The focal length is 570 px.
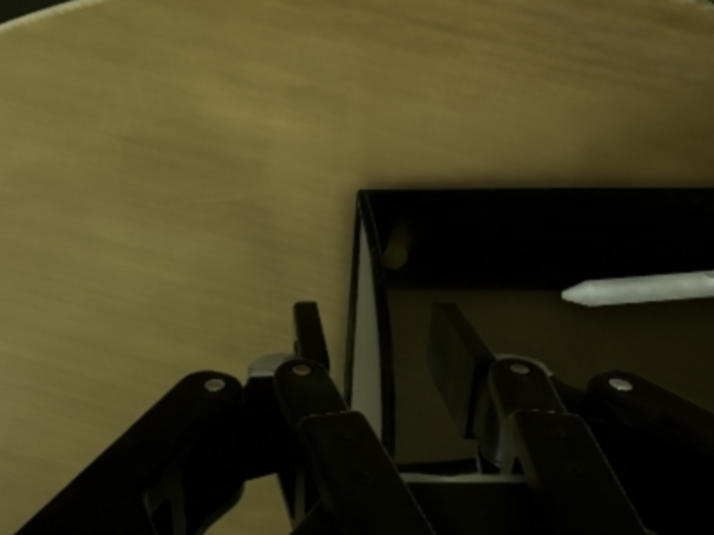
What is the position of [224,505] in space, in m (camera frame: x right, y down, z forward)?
(-0.029, 0.048, 0.115)

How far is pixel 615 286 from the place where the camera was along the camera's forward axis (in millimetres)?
247

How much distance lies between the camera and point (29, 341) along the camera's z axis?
22.9 cm

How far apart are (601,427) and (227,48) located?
0.167 meters

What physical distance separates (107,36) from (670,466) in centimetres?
20.8

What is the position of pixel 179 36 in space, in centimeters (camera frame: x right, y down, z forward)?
(-6.7, -8.5, 19.8)

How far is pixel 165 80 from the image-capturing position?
0.203 m

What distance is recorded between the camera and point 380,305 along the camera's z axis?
184 mm

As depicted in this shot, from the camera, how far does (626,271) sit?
255mm

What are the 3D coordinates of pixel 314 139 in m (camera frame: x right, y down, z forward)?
(-0.020, -0.050, 0.219)

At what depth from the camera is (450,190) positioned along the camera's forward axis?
9.08 inches

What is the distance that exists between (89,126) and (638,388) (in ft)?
0.632

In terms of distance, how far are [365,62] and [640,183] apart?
119mm

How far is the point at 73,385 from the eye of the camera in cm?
23.9

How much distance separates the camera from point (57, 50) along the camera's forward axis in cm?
19.3

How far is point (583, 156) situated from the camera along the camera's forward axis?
23.9 centimetres
